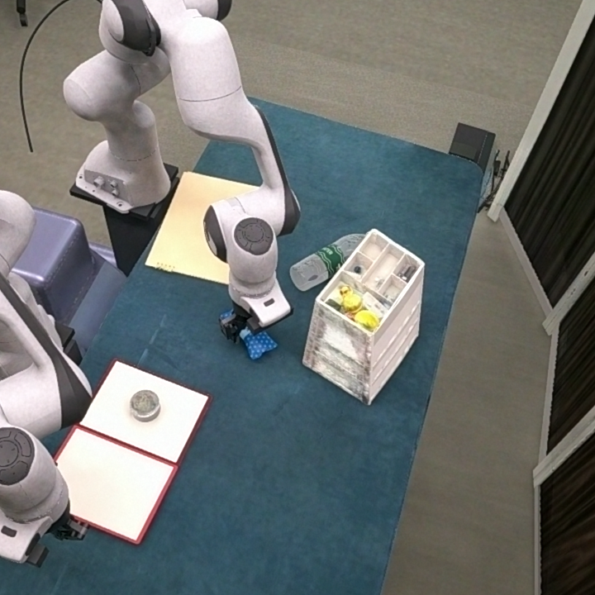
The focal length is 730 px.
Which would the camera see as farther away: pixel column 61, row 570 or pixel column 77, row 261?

Pixel column 77, row 261

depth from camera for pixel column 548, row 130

2.31 m

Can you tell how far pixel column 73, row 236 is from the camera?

1.64 m

